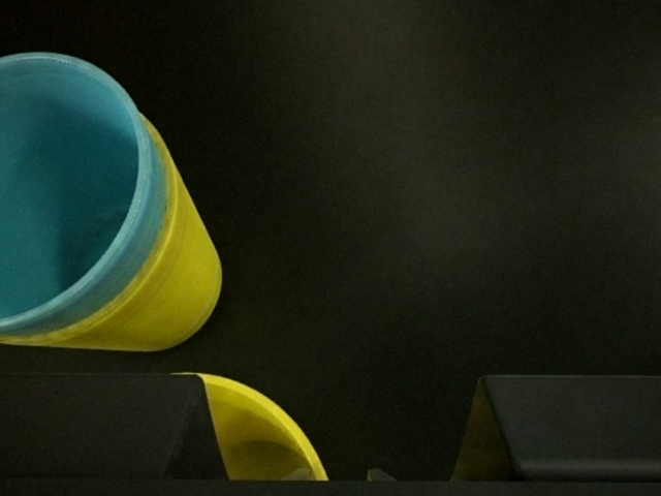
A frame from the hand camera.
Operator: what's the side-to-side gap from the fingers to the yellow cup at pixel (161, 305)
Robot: left 5.5 centimetres
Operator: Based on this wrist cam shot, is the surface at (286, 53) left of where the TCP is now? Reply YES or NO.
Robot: YES
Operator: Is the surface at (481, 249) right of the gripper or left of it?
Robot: right
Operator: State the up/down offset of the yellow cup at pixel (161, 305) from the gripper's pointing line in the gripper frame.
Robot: up 1.2 centimetres
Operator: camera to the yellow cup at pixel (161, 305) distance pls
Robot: 20.2 centimetres
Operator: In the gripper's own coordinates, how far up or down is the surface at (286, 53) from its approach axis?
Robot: up 5.6 centimetres
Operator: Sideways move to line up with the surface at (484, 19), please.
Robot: right 6.2 centimetres
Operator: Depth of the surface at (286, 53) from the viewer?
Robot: 29.3 centimetres
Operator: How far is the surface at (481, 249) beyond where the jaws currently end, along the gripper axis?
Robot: 10.9 centimetres
